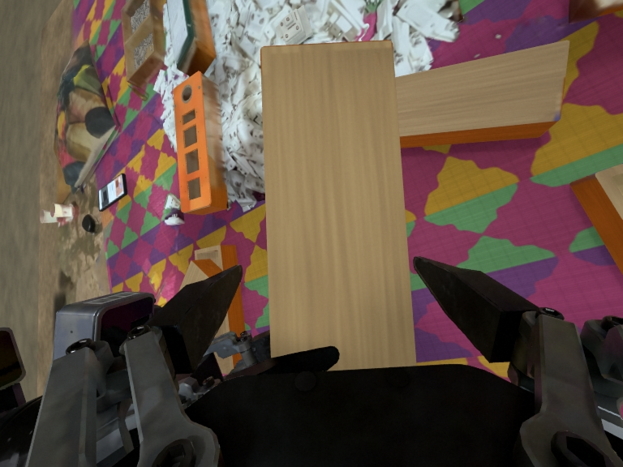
Query: Is the wooden tray @ (158, 41) less than 1200 mm from the camera? Write 1 for yes and 0 for no.
Result: 1
Query: From where the camera is, is pixel (191, 57) the more distant one compared to pixel (264, 100)? Write 1 for yes and 0 for no.
Result: 1
Query: Is the gap between the camera and the patterned cushion @ (86, 104) smaller than 400 mm? Write 1 for yes and 0 for no.
Result: 0
Query: What distance separates the long wooden block @ (338, 293) from the camera?
Result: 117 mm
Query: Pixel (448, 74) — depth?
Result: 252 mm
Query: the long orange box @ (199, 121) vs pixel (402, 100), which is further away
Result: the long orange box @ (199, 121)
Query: So how much further back is pixel (194, 152) than pixel (336, 354), then?
Result: 316 mm
Query: How much distance separates the camera from the white socket @ (299, 28)?
Result: 334 mm
